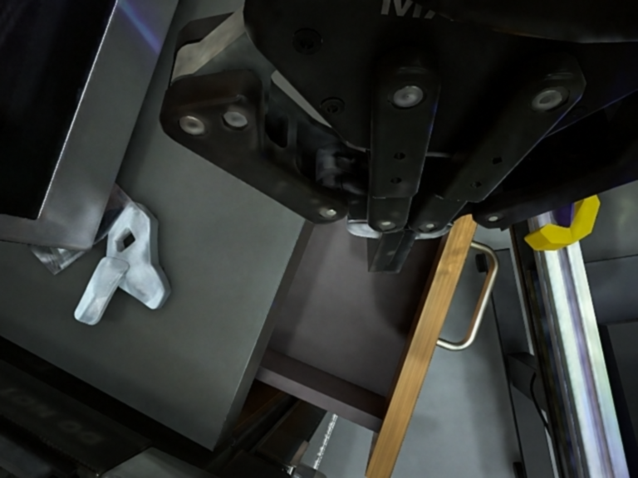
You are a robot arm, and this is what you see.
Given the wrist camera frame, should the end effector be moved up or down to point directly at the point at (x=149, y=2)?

up

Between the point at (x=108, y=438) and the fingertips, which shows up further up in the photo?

the fingertips

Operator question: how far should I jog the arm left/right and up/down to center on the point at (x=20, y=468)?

left: 20.1 centimeters; down: 8.6 centimeters

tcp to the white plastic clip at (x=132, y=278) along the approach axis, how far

16.3 centimeters

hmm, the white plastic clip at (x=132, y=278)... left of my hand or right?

left

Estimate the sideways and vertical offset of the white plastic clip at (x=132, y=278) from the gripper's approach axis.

left: 17.0 centimeters; up: 4.5 centimeters

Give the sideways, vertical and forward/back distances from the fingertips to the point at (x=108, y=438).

left: 16.6 centimeters; down: 7.0 centimeters; forward: 16.7 centimeters

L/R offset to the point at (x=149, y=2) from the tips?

left: 15.2 centimeters

